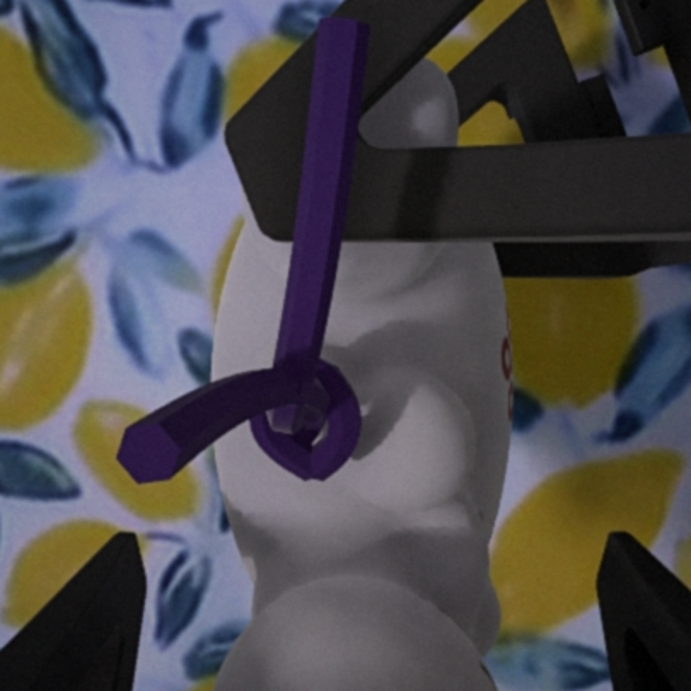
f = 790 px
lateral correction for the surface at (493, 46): right
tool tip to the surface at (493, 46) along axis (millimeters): 99
